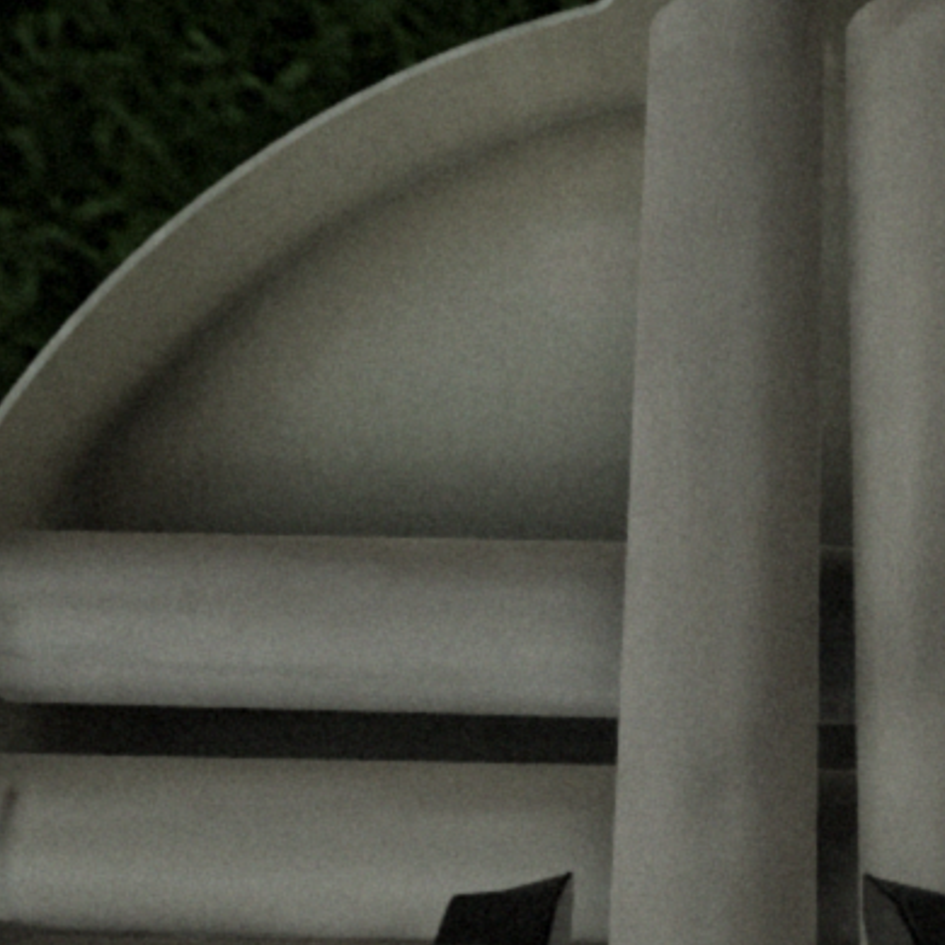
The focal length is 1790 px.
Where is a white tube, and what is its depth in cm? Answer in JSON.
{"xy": [258, 597], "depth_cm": 29.3}
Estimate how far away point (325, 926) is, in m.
0.28
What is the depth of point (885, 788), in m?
0.25
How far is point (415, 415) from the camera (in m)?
0.33
